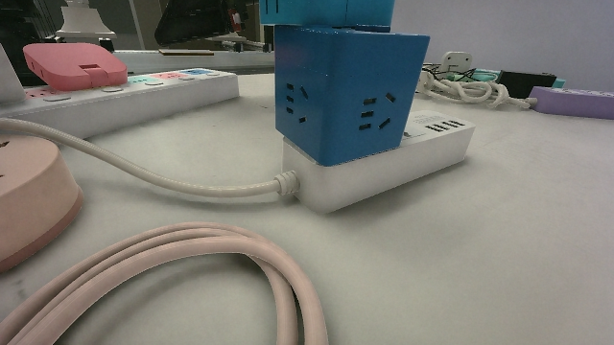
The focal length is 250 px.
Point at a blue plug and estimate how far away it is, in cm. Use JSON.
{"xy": [347, 114], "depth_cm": 11.2}
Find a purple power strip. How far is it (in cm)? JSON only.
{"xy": [595, 103], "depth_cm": 34.7}
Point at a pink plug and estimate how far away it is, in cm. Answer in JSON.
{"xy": [68, 59], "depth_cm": 22.9}
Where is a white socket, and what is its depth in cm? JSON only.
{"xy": [440, 149], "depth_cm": 18.0}
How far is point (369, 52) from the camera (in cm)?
10.2
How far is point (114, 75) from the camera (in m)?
0.245
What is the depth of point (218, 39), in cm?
102.2
